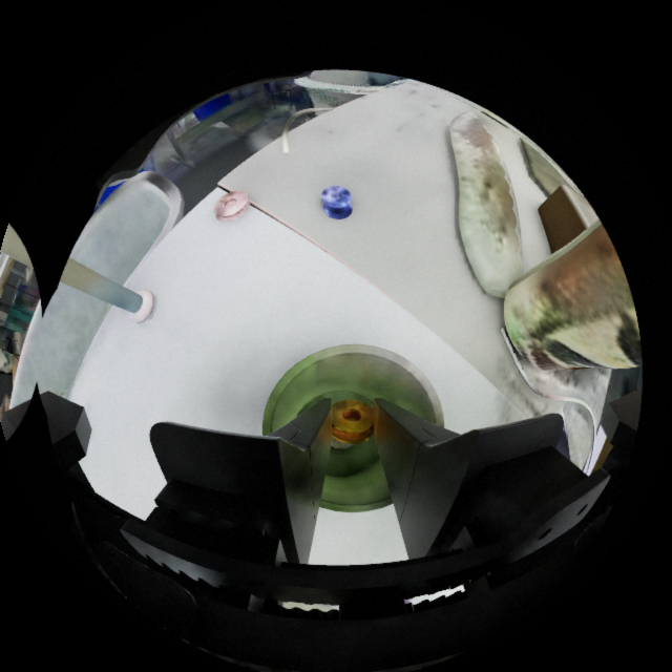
Relative to the camera, the white charging cable @ (554, 398) is deeper than pixel (569, 356) by 1.7 in.
Seen from the camera, of pixel (490, 120) and pixel (363, 242) the further one is pixel (490, 120).
The Euclidean distance from the white charging cable @ (554, 398) to the pink bobbin @ (233, 208) measures 13.2 in.
Seen from the camera, pixel (561, 330) lies at a depth of 4.0 in.
The estimated depth of the pink bobbin @ (233, 208) from the camera is 6.9 in.
